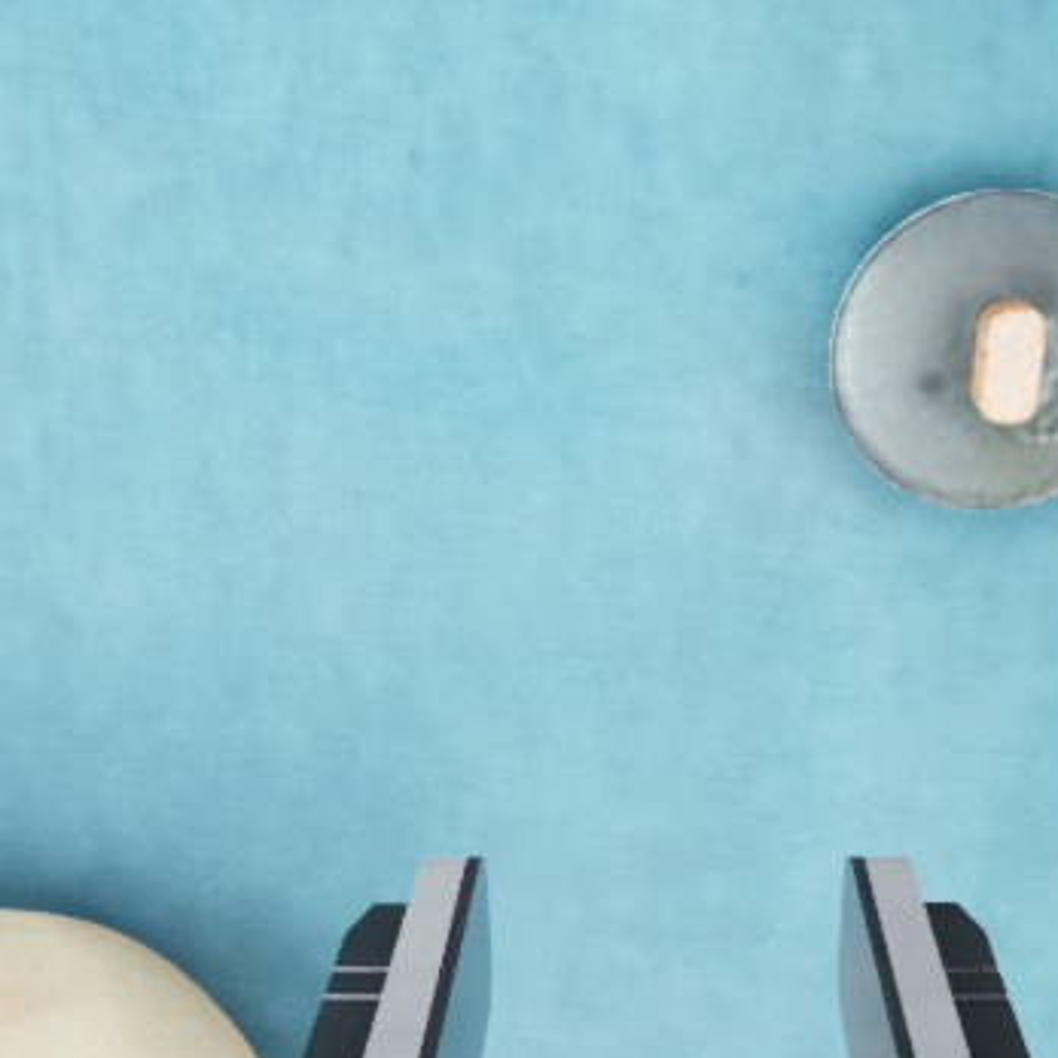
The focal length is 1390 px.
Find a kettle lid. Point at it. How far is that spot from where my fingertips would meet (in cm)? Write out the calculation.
Where the fingertips would meet: pixel (665, 950), depth ≈ 15.6 cm
Kettle lid: pixel (1022, 358), depth ≈ 25.1 cm
Forward = object depth − fingertip depth = 25.1 − 15.6 = 9.5 cm
Right of the fingertips ≈ 6.5 cm
Down from the fingertips ≈ -7.7 cm
Straight-line distance = √(forward² + right² + down²) = √(9.5² + 6.5² + (-7.7)²) = 13.8 cm
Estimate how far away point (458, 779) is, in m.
0.314
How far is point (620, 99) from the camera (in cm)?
25.8
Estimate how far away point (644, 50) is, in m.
0.255
